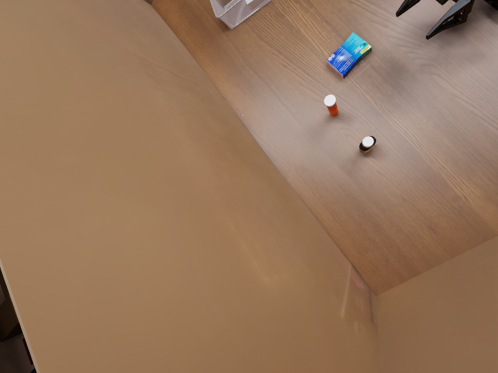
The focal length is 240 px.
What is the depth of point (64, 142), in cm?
31.5
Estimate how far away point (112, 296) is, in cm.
24.1
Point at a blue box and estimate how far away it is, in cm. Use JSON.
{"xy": [358, 47], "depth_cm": 75.6}
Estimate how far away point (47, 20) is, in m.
0.457
